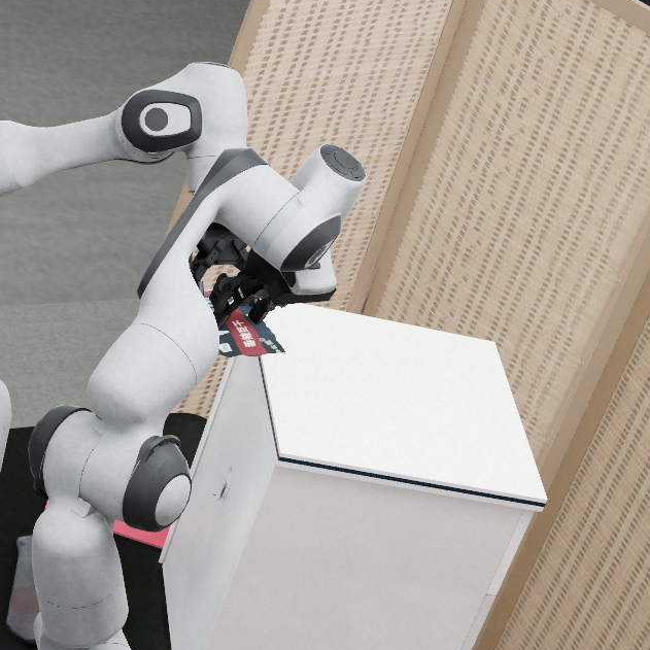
> Camera distance of the white cabinet at (328, 497)?
Approx. 11 feet.
> Camera distance of the spot at pixel (141, 327)?
Approx. 9 feet.
> Camera distance of the spot at pixel (319, 573)?
Approx. 11 feet.
> Camera distance of the spot at pixel (113, 480)?
Approx. 9 feet.
> Camera distance of the spot at pixel (363, 536)?
Approx. 11 feet.
> Camera distance of the spot at pixel (328, 265)?
Approx. 10 feet.
